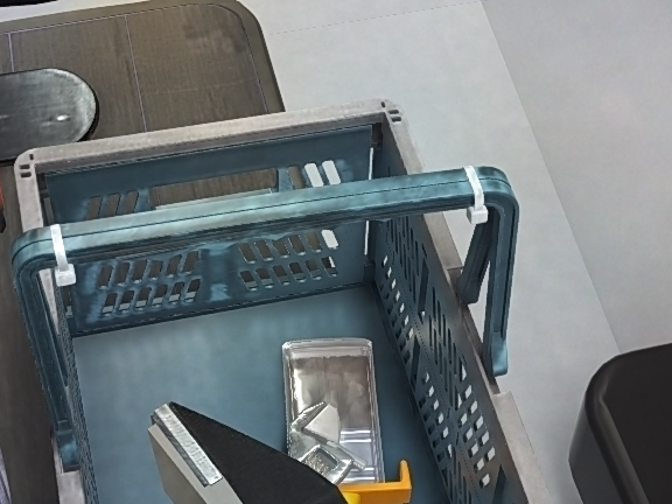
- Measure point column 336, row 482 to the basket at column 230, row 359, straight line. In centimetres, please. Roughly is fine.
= 11
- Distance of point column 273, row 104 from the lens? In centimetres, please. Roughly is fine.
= 92
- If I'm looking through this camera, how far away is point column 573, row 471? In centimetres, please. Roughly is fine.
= 147
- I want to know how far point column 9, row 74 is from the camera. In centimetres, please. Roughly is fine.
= 93
